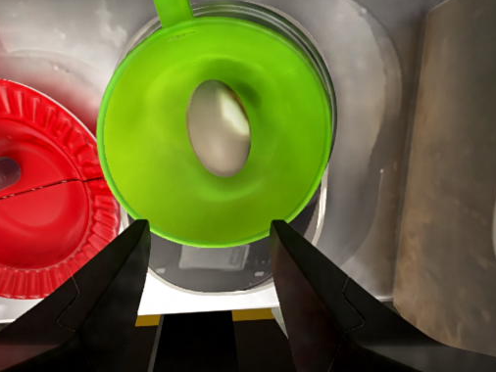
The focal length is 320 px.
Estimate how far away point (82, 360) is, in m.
0.064
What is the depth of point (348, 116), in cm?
24.7
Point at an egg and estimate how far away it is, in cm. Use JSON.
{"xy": [216, 152], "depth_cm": 17.3}
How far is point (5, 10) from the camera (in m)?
0.224
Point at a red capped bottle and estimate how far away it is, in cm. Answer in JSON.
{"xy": [6, 170], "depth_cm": 23.4}
